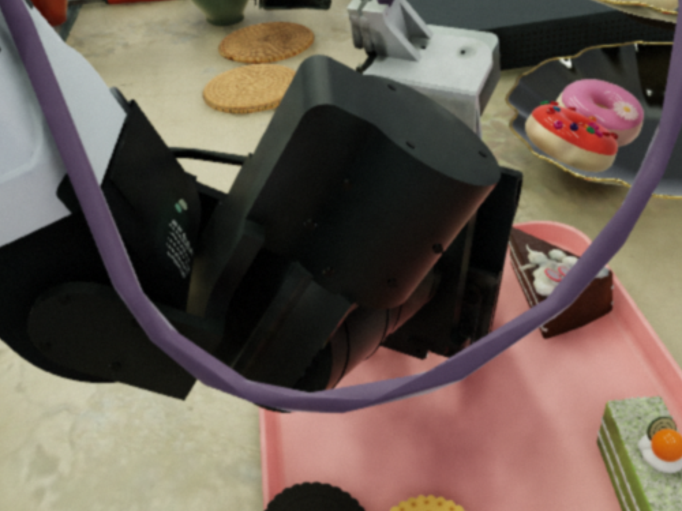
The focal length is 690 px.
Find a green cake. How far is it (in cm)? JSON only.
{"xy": [651, 436], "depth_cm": 29.7}
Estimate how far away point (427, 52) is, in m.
0.302
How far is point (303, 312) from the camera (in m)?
0.235
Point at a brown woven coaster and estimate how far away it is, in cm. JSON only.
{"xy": [223, 89], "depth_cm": 69.3}
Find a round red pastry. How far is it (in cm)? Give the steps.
Position in the image: (600, 146)
Opposite edges: (529, 117), (615, 157)
Size in pixels = √((615 - 529)² + (157 - 117)²) = 95 px
Actual size ≈ 6.7 cm
Distance = focal length · actual size / size in pixels = 690 · 6.7 / 95 = 48.7 cm
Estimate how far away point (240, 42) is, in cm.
78.8
